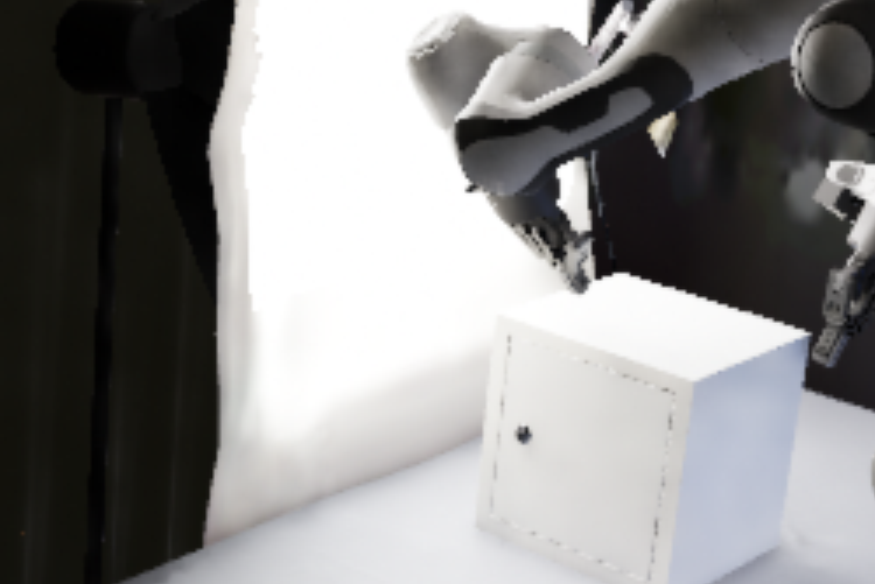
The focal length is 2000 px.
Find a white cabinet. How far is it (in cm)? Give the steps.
Location: (649, 396)
Edge pixels: (487, 417), (790, 462)
Size in the image = √((790 - 487)² + (462 - 417)²) = 306 px
Physical size ≈ 33.2 cm
Depth = focal length · physical size / size in the image = 2000 · 33.2 / 306 = 217.0 cm
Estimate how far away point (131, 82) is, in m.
2.447
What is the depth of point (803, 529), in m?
2.251
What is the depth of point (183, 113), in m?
2.475
